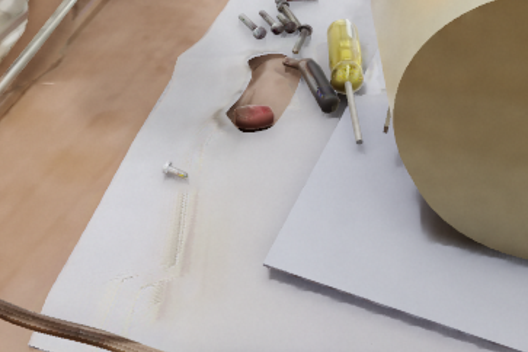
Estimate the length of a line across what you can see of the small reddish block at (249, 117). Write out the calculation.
Physical span ~ 1.9 cm
Edge pixels: (234, 117), (274, 117)
Apparent span = 274 - 234 = 40 px
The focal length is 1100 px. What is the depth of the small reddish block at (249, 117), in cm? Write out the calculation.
Distance = focal length * physical span / apparent span = 1100 * 1.9 / 40 = 52.2 cm
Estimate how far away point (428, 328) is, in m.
0.42
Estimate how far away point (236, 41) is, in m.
0.55
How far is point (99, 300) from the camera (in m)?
0.43
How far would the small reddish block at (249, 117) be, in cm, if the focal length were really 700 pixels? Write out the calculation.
Distance = focal length * physical span / apparent span = 700 * 1.9 / 40 = 33.2 cm
